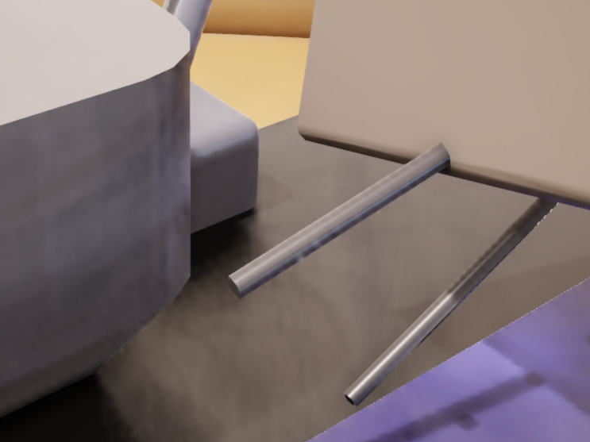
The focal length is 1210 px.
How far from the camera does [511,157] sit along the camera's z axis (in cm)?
23.3

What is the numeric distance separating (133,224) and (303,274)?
105mm

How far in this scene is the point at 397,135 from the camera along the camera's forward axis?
0.881 feet

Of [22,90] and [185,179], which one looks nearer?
[22,90]

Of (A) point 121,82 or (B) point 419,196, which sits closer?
(A) point 121,82

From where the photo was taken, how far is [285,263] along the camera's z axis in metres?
0.239

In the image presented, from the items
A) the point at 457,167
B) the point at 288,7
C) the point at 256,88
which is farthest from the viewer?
the point at 288,7

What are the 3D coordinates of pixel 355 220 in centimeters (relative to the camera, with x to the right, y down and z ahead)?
(1.2, 0.0, 24.4)

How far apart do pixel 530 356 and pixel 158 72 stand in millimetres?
122

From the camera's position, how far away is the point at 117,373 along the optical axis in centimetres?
33.2

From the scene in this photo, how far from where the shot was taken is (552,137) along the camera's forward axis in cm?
22.1

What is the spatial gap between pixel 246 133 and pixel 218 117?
11 mm

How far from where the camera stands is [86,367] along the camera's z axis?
31.6cm

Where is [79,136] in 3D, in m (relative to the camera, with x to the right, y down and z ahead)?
(-0.046, -0.018, 0.257)

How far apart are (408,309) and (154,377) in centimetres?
8.0

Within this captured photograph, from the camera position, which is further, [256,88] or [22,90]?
[256,88]

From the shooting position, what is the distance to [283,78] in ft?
3.659

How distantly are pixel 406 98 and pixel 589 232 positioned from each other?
16.1 centimetres

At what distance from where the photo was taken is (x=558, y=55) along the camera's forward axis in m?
0.217

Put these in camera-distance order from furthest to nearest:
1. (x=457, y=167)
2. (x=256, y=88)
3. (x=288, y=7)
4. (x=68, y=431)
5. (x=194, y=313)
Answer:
1. (x=288, y=7)
2. (x=256, y=88)
3. (x=194, y=313)
4. (x=68, y=431)
5. (x=457, y=167)

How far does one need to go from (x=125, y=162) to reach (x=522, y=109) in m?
0.091

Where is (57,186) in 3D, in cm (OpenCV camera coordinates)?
(-5.1, -0.7, 25.9)

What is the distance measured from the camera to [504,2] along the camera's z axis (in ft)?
0.750
